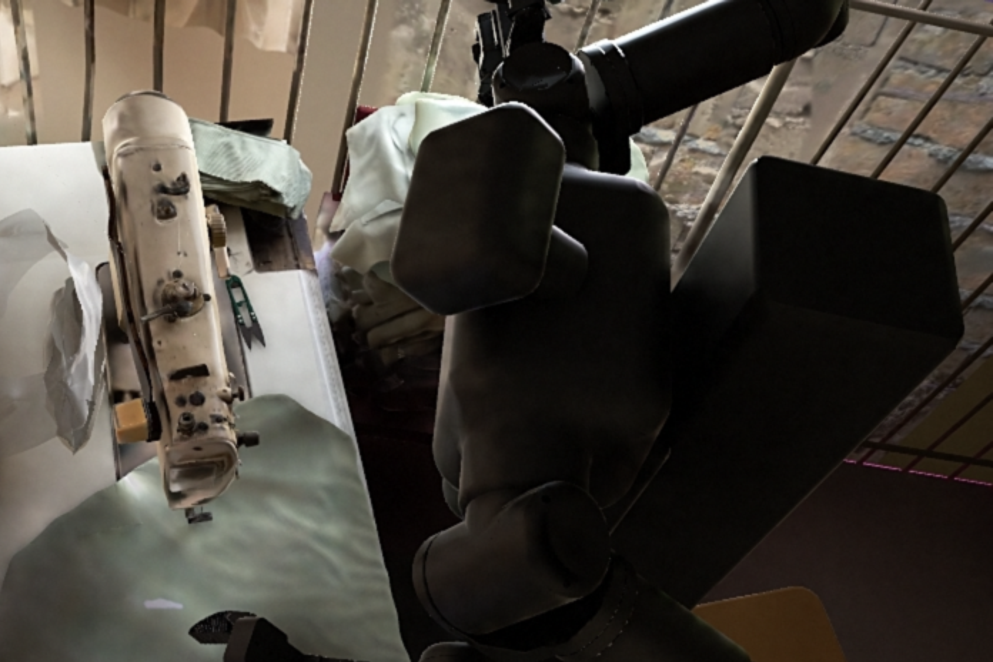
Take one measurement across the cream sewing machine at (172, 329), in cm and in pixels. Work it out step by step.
Real size ~ 56.5 cm
Edges: (146, 94), (194, 523)
Size in pixels = sqrt((194 - 146)**2 + (523 - 94)**2) = 432 px
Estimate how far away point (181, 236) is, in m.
1.51
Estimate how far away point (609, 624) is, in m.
0.91
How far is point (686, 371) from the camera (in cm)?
101.4
